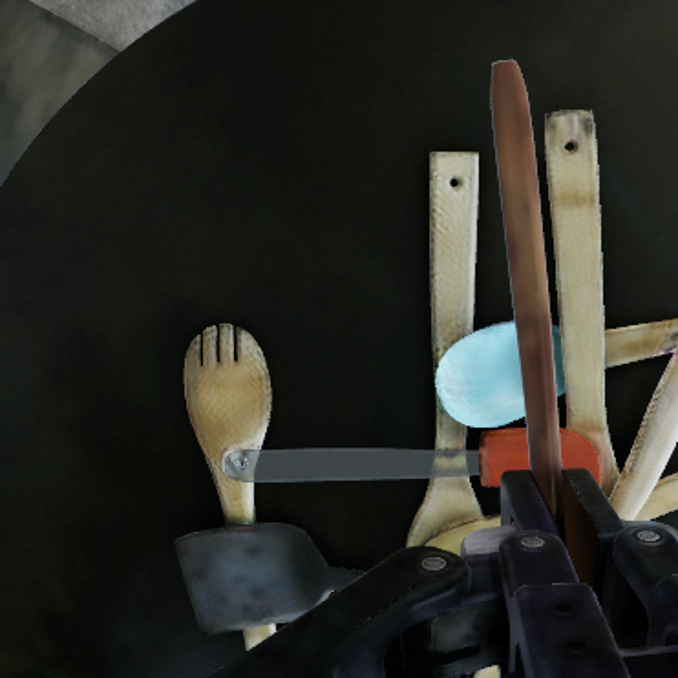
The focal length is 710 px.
Between the wooden spoon at column 538, row 393 and the wooden fork at column 225, row 426, the distance is 326 mm.
Between the surface at column 337, row 271 and the utensil at column 510, row 443, the distance is 146 mm.
Between the surface at column 209, row 339 and the surface at column 90, row 165, the distance is 151 mm.
